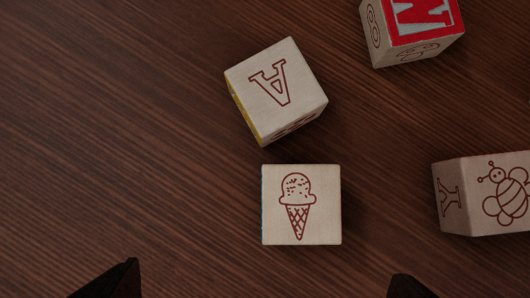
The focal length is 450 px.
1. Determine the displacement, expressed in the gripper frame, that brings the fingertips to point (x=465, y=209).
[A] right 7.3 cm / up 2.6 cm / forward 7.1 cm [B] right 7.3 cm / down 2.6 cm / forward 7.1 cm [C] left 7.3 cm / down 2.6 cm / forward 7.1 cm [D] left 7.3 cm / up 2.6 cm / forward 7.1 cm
B
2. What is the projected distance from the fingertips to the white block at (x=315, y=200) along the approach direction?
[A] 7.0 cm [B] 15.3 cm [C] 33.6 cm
A
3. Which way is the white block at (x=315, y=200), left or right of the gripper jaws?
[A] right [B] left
A
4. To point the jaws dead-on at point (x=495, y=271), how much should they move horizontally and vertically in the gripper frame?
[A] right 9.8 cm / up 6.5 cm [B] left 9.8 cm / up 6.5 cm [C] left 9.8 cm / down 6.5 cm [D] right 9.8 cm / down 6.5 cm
D
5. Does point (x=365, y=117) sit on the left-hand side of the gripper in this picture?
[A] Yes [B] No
B
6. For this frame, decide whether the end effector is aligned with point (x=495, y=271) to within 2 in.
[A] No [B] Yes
A
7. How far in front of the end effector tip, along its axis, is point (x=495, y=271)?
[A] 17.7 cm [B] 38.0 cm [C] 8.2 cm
C
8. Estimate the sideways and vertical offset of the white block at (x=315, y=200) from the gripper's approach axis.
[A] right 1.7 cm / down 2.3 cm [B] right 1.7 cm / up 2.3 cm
A
